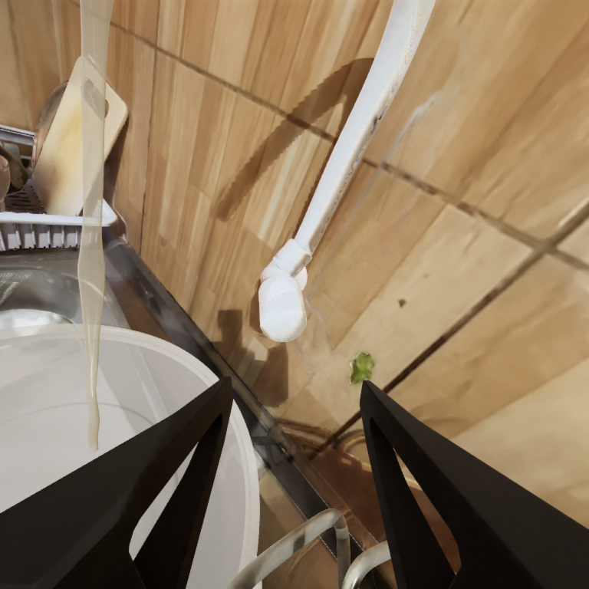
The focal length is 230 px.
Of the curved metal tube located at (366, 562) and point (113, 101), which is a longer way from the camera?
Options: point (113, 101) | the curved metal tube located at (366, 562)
point (113, 101)
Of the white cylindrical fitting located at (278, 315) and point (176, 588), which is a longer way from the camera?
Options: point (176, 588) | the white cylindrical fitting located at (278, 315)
the white cylindrical fitting located at (278, 315)
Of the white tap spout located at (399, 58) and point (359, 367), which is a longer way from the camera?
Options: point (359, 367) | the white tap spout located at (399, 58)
point (359, 367)
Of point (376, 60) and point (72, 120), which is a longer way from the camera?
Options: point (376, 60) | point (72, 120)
point (72, 120)
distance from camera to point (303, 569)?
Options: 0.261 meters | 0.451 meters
0.261 meters
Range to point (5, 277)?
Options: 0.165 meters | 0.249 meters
0.249 meters
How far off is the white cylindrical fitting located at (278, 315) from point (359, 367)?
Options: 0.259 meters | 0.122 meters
0.122 meters
